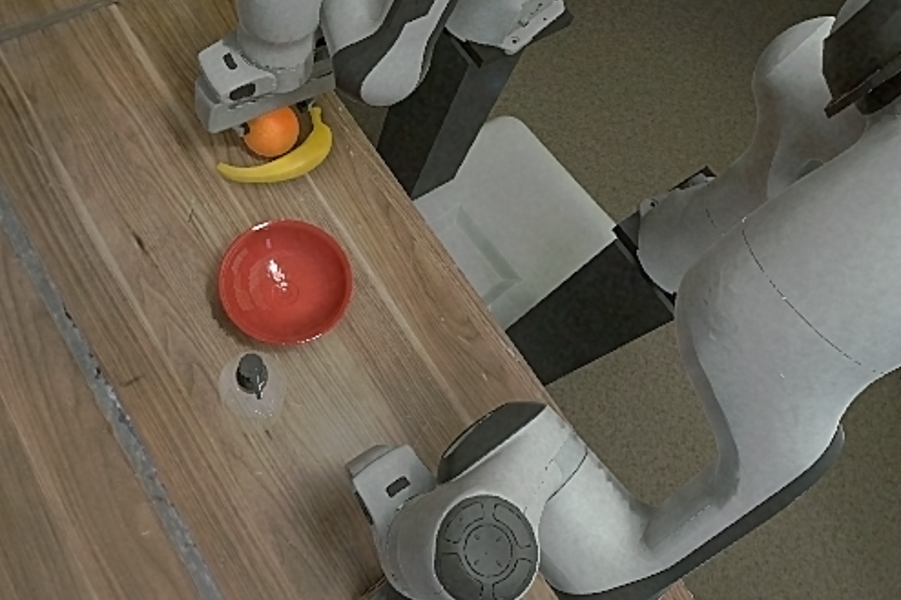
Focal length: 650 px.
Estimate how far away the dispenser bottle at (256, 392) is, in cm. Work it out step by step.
True size ≈ 6.5 cm
Opposite edges: (218, 392), (284, 392)
Size in the image = 284 - 218 = 66 px
Depth = focal length × true size / size in the image = 650 × 6.5 / 66 = 64.0 cm
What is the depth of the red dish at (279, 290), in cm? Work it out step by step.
True size ≈ 16.3 cm
Opposite edges: (217, 281), (352, 281)
Size in the image = 352 - 217 = 135 px
Depth = focal length × true size / size in the image = 650 × 16.3 / 135 = 78.5 cm
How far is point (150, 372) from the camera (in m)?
0.781
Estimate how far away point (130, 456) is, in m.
0.741
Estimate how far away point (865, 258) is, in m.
0.315
